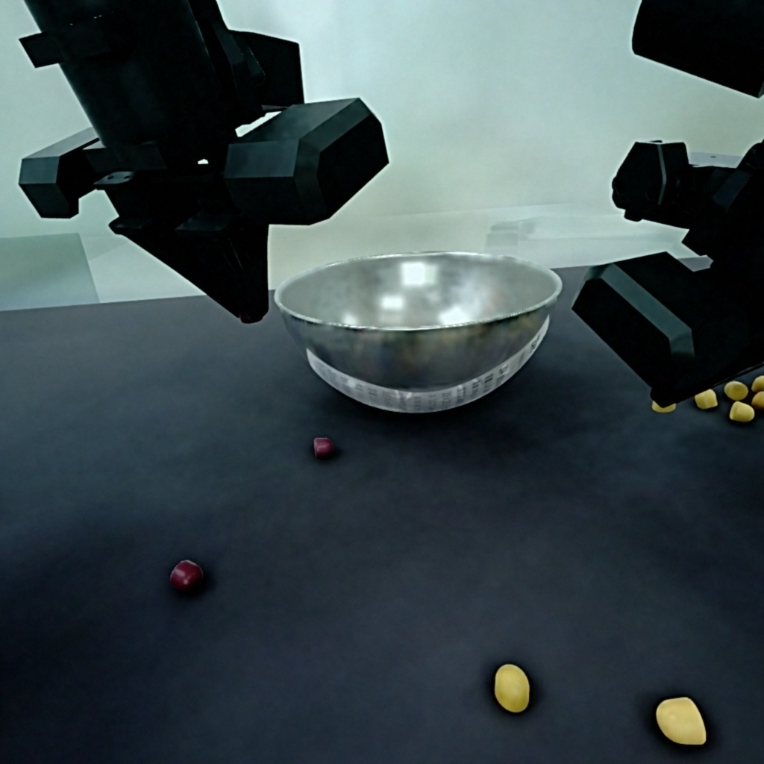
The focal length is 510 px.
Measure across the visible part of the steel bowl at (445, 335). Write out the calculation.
Physical span ≈ 16.9 cm
Edges: (287, 332), (545, 332)
Span in the image = 545 − 287 = 258 px
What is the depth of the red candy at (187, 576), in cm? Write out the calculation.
Physical span ≈ 1.4 cm
Edges: (173, 569), (200, 583)
Span in the image = √((200 − 173)² + (583 − 569)²) = 30 px
Distance from the camera = focal length × physical span / span in the image = 510 × 1.4 / 30 = 23.8 cm
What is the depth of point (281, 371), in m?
0.48
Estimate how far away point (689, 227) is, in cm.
25.1
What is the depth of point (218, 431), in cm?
38.5
